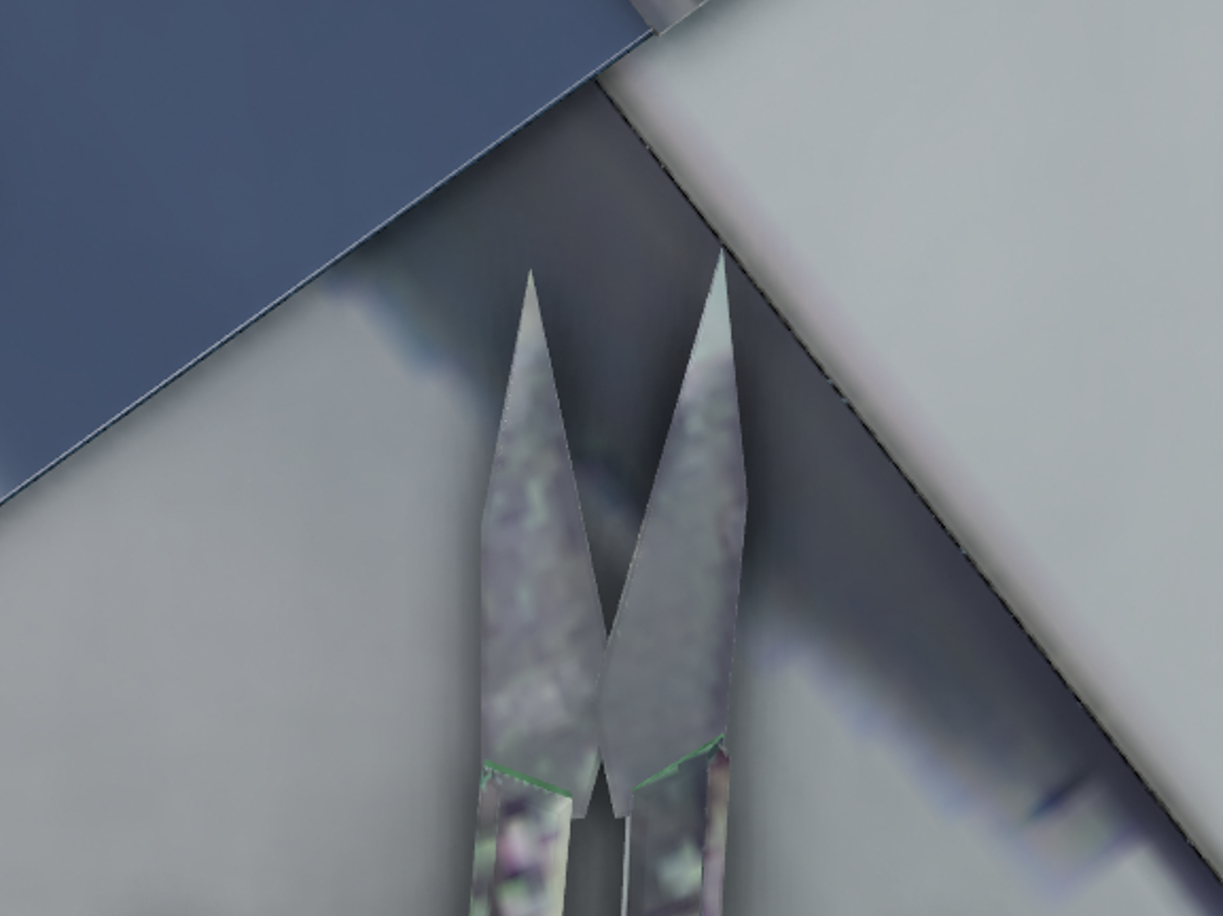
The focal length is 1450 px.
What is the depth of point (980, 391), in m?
0.117
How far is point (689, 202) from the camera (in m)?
0.118
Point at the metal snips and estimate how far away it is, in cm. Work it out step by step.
Position in the image: (530, 762)
Endpoints: (481, 609), (735, 619)
Size in the image = √((735 − 481)² + (619 − 609)²) = 254 px
Physical size ≈ 1.9 cm
Distance from the camera = focal length × physical size / size in the image = 1450 × 1.9 / 254 = 10.8 cm
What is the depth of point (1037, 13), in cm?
11.8
